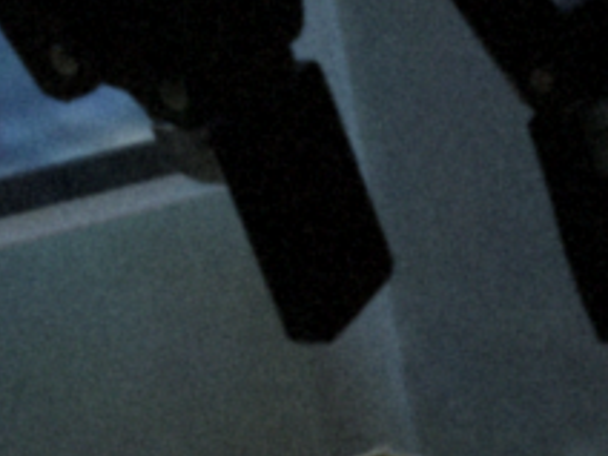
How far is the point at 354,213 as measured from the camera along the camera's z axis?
0.50 meters

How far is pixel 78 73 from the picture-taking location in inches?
19.22

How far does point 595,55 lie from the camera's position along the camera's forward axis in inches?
17.43

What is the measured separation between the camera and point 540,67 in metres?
0.44
